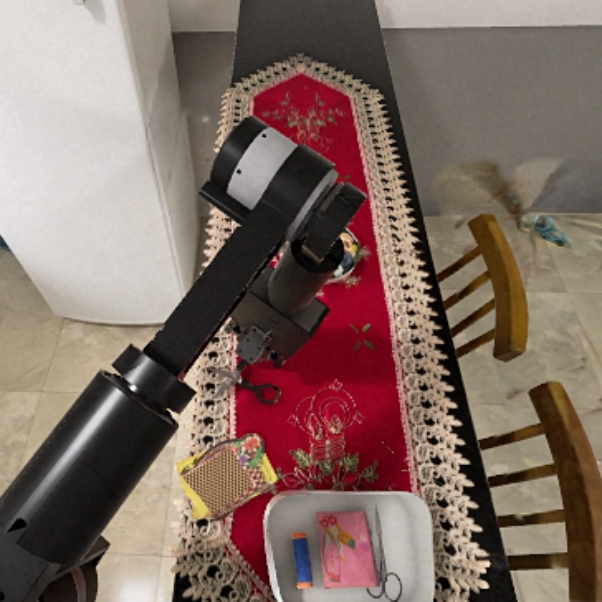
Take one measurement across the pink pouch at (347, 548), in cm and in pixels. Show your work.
Real span ≈ 6.1 cm
Edge pixels: (321, 551), (371, 546)
Span in pixels = √((371 - 321)² + (551 - 546)²) = 50 px
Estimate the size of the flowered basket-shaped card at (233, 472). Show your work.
Real span ≈ 10.2 cm
Edge pixels: (198, 495), (264, 453)
Span in pixels = √((264 - 198)² + (495 - 453)²) = 78 px
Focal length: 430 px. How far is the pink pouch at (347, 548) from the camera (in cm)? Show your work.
Distance from the camera = focal length · real span / span in pixels = 430 · 6.1 / 50 = 52.5 cm
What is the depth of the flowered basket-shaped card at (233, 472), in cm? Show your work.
Distance from the camera = focal length · real span / span in pixels = 430 · 10.2 / 78 = 56.2 cm
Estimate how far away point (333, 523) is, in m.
0.531
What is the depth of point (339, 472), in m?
0.580
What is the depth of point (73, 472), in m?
0.253
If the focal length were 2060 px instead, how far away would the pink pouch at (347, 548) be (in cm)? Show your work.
Distance from the camera = focal length · real span / span in pixels = 2060 · 6.1 / 50 = 251.3 cm
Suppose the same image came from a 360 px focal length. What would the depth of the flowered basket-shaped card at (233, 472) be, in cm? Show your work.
Distance from the camera = focal length · real span / span in pixels = 360 · 10.2 / 78 = 47.1 cm
